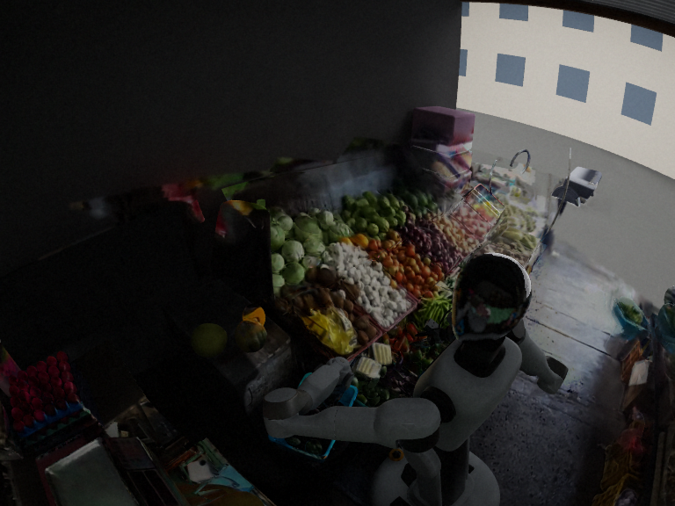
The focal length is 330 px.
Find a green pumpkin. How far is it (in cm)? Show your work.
Position in the image: (253, 335)
Endpoints: (234, 336), (266, 336)
Size in pixels = 266 - 234 = 32 px
Physical size ≈ 13.0 cm
Depth = focal length × physical size / size in pixels = 330 × 13.0 / 32 = 134.1 cm
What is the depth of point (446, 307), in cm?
170.3
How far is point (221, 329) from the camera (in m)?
1.33
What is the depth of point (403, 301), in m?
1.74
